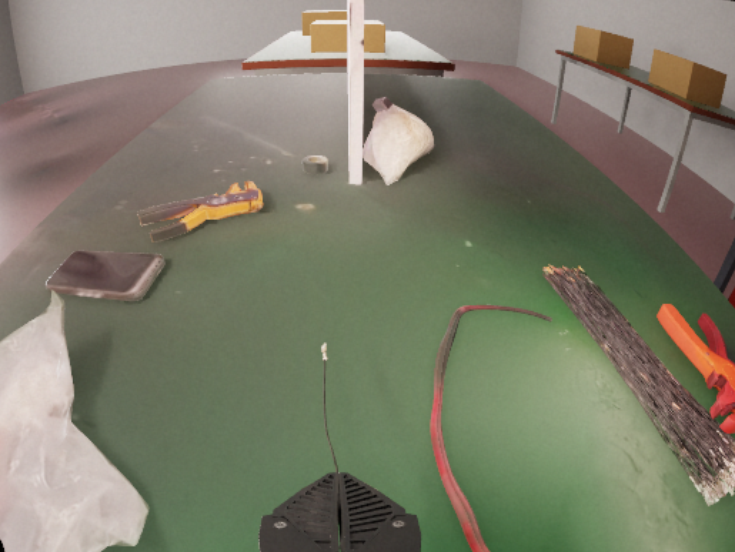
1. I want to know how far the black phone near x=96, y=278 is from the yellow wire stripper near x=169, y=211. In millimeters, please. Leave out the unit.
160
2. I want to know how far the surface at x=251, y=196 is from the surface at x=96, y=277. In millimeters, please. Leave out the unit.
229
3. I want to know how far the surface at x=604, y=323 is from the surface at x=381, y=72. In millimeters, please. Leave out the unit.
1795
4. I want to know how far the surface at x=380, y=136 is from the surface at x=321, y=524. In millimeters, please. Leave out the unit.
588
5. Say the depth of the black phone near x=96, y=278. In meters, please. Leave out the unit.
0.406
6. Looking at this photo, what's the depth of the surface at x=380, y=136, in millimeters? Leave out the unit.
638
